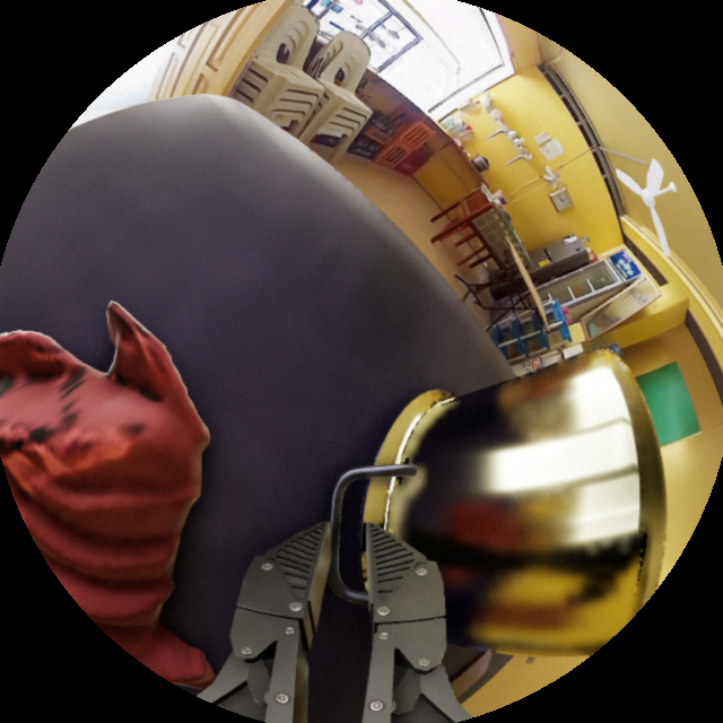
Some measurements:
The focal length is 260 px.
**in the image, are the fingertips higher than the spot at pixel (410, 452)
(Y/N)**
N.

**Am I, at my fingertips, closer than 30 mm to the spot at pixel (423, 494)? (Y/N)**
N

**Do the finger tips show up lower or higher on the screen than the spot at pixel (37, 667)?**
In the picture, the finger tips appear higher than the spot at pixel (37, 667).

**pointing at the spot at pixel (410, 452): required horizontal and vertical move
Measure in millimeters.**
Jog 41 mm right and 46 mm up.

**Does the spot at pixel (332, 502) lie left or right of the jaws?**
For the spot at pixel (332, 502), it's left.

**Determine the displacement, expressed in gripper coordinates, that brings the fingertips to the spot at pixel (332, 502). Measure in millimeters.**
It's 10 mm left, 19 mm up and 17 mm forward in the gripper's frame.

